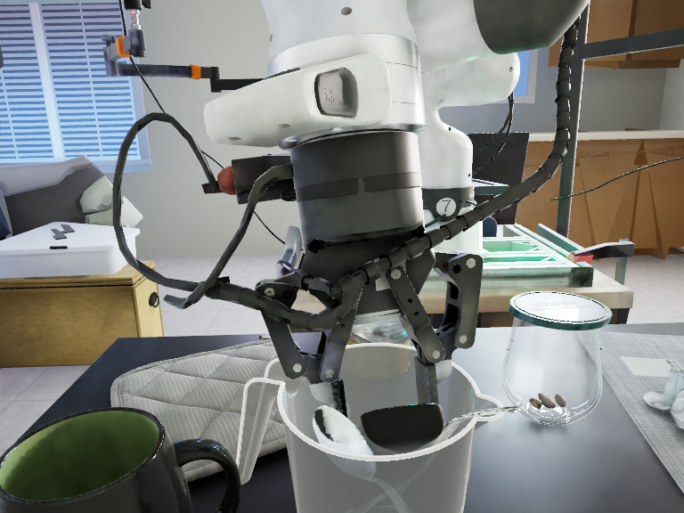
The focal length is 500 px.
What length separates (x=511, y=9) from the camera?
0.29 m

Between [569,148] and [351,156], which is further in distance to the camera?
[569,148]

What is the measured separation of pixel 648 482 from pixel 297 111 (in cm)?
40.6

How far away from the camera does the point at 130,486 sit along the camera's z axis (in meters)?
0.26

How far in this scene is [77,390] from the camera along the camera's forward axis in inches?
22.27

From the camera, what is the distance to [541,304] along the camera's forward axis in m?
0.47

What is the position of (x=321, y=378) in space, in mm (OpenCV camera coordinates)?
(-12, 72, 297)

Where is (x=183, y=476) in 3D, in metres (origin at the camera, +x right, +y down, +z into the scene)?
(-0.096, 0.134, 0.307)

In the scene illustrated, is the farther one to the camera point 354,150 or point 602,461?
point 602,461

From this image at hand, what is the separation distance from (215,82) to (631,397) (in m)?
0.95

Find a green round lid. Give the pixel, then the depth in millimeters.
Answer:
[569, 307], 464 millimeters

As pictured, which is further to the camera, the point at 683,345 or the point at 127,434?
the point at 683,345

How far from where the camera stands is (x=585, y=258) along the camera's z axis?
3.018 feet

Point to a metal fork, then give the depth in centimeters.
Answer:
(449,427), 29.4 centimeters

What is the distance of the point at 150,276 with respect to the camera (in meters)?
0.31

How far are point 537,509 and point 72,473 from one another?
13.02 inches

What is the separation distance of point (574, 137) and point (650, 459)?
85.5cm

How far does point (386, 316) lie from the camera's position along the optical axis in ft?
1.00

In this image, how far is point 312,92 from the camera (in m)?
0.22

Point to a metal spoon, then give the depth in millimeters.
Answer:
(333, 431), 259 millimeters
